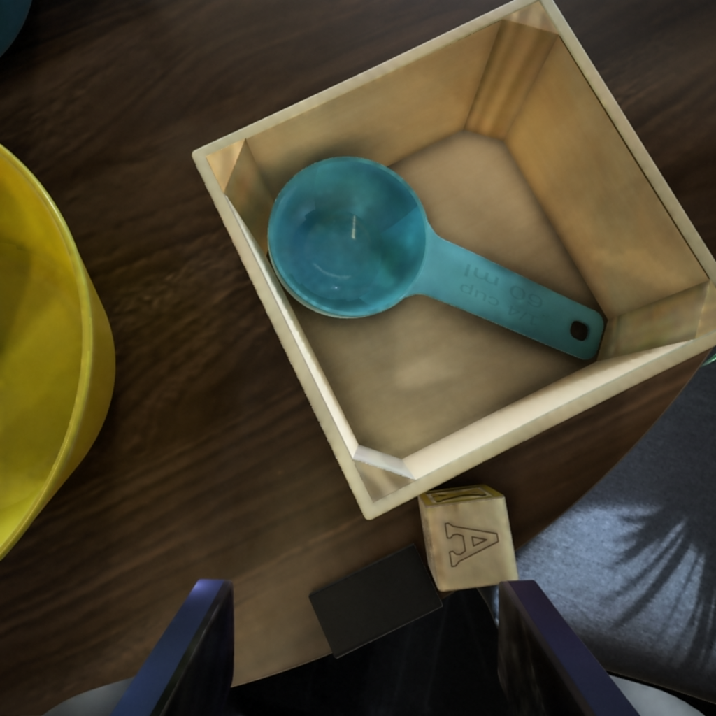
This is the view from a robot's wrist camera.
Prompt: Estimate the distance between the camera and the wooden cube located at <454, 560>. Answer in metres. A rough figure will do.
Response: Roughly 0.16 m

Prompt: So is the blue scoop located at <352, 212> further from the camera than 0.4 m, would you say?
Response: No

Prompt: What's farther from the viewpoint: point <444, 714> or point <190, 701>?
Response: Point <444, 714>

Prompt: Which of these is closer to the viewer: point <54, 208> or point <228, 526>?
Response: Point <54, 208>

Prompt: Estimate the depth separation of point <3, 10> relative to point <301, 350>. Answer in metres. A rough figure will do.
Response: Roughly 0.06 m

Prompt: Point <282, 425> is how far from the camera? Answer in metres. A rough figure will do.
Response: Roughly 0.19 m

Prompt: How much is the distance from the blue scoop located at <352, 212> to the wooden cube located at <454, 560>? Answer in metres. A rough figure will do.
Response: Roughly 0.14 m

